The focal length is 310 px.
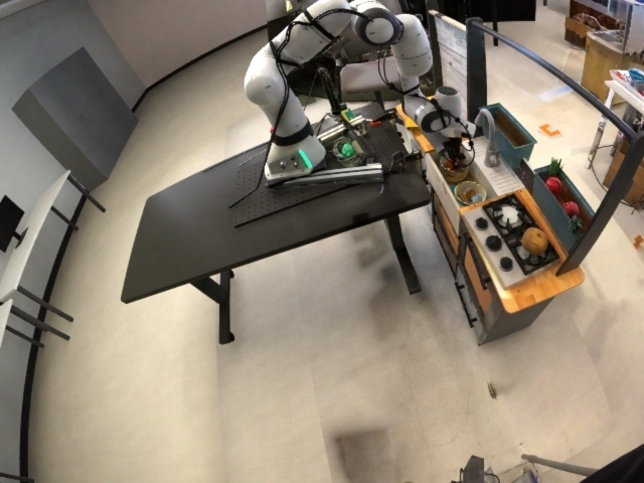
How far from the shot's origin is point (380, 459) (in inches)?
41.97

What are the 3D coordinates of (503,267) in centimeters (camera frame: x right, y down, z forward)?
(52.8, 7.5, 78.2)

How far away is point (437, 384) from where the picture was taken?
1.179m

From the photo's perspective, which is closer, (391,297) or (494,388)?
(494,388)

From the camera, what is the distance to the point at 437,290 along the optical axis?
56.15 inches

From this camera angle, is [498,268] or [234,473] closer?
[498,268]

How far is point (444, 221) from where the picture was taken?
131.8 centimetres

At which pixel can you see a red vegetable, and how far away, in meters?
[572,212], 0.650 meters

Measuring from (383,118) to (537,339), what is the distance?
1.187 m

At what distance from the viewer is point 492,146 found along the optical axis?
95.0 centimetres

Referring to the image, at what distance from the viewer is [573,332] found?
3.456ft

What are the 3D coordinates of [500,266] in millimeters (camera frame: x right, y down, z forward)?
(524, 72, 793)

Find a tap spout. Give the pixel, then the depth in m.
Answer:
[490,146], 0.953 m

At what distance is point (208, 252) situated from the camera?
3.336ft

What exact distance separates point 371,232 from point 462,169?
694mm

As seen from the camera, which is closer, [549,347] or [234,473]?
[549,347]

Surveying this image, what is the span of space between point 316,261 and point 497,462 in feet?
4.605

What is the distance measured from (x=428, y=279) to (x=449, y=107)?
2.886ft

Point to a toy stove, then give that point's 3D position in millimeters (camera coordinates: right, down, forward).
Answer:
(505,215), at (597, -83, 872)

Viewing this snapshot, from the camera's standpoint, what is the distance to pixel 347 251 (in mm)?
1725
